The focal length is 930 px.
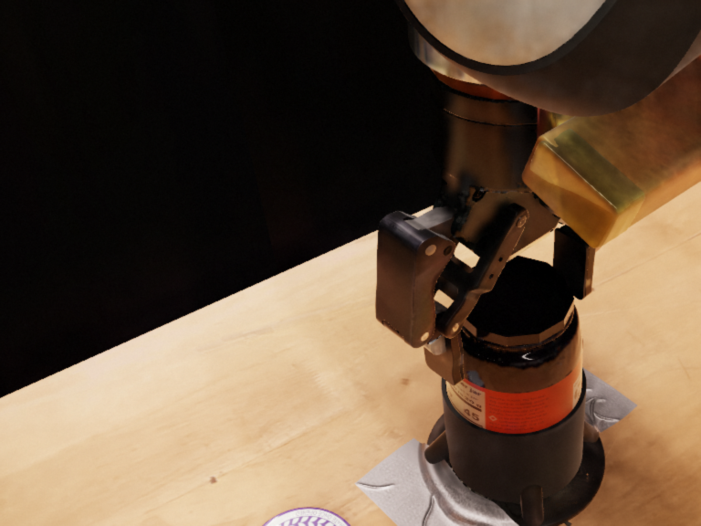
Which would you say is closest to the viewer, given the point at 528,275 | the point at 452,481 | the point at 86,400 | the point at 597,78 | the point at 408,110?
the point at 597,78

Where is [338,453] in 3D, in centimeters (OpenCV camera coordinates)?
(-0.8, 11.8, 57.8)

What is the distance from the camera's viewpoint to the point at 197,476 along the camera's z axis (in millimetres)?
577

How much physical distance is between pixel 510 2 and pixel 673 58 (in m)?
0.04

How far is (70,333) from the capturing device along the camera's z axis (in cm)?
96.3

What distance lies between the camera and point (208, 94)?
0.83 m

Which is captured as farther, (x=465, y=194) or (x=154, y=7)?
(x=154, y=7)

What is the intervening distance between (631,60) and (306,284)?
511 millimetres

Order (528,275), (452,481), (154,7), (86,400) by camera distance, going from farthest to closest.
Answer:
(154,7), (86,400), (452,481), (528,275)

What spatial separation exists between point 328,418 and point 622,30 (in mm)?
438

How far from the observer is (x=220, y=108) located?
0.84m

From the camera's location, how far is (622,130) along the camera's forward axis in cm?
31.4

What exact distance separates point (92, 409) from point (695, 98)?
0.45 m

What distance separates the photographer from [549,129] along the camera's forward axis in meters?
0.32

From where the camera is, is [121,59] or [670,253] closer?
[670,253]

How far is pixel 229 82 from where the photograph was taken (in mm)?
829

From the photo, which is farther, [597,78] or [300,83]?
[300,83]

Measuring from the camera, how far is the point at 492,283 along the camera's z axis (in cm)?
42.4

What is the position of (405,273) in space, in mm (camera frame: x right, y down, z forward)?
(24, 4, 398)

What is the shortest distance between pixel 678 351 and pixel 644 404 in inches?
2.06

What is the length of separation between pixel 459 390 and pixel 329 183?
1.936ft

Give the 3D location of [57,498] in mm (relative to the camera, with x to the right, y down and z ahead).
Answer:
(-181, 145, 576)

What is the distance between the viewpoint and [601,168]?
0.991ft
